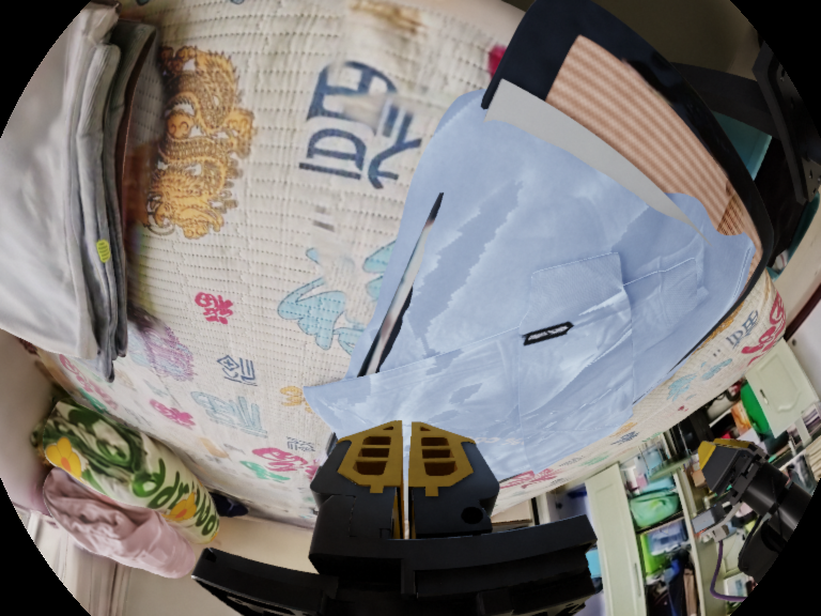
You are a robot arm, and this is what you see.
Aligning with the light blue garment at (604, 287). Lateral correction? Vertical correction?
[A] left 16 centimeters, down 5 centimeters
[B] right 16 centimeters, up 5 centimeters
[C] right 16 centimeters, down 5 centimeters
[D] left 16 centimeters, up 5 centimeters
[B]
From the camera, how far is the grey board at (601, 156)?
[A] 7 centimeters
[B] 16 centimeters
[B]
Which side of the fingers is the grey board at (601, 156) on, and how far over?
[A] left 13 centimeters
[B] right 13 centimeters
[B]
need to line the fingers up with the grey folded garment at (94, 211), which way, left or right?
[A] right
[B] left
[B]
For the next grasp on point (545, 81), shift left or shift right?
[A] right
[B] left
[A]
